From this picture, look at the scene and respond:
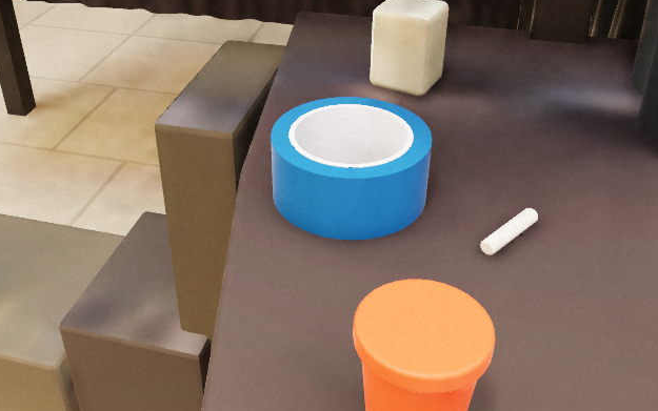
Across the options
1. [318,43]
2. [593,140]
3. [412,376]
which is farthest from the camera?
[318,43]

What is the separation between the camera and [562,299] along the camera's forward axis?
0.431 metres

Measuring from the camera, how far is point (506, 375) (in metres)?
0.385

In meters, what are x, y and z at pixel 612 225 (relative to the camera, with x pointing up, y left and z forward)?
(-0.012, -0.176, 0.486)

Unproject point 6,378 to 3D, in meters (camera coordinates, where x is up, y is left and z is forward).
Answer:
(-0.205, 0.380, 0.876)

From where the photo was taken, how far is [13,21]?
1622 mm

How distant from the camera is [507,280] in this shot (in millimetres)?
443

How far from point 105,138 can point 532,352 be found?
1.408 meters

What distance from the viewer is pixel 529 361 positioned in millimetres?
393

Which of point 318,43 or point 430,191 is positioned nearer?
point 430,191

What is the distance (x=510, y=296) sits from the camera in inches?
16.98

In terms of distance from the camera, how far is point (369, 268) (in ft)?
1.471

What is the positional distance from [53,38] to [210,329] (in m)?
1.580

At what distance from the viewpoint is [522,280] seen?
0.443 m

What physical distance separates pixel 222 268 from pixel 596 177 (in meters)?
0.371

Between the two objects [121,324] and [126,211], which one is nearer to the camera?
[121,324]

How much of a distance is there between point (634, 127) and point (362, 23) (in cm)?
28.4
